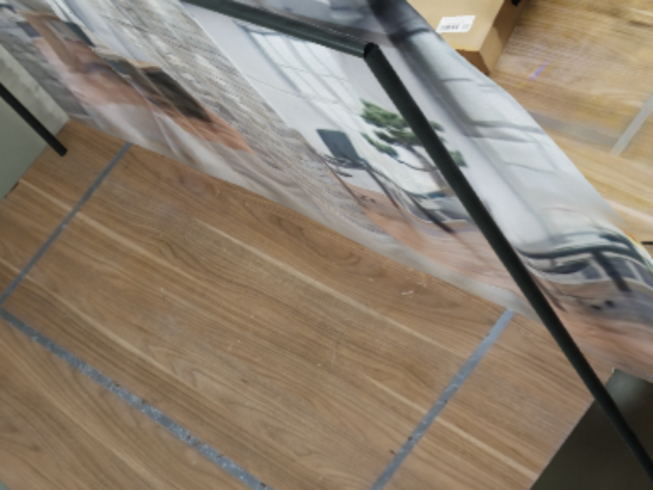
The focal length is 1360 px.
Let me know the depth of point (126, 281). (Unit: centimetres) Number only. 252
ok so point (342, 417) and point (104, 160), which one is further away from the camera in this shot point (104, 160)
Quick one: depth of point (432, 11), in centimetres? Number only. 237
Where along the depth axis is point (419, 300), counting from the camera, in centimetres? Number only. 217
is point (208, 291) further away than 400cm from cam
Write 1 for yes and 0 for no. 0
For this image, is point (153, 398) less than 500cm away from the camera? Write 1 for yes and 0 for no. 1
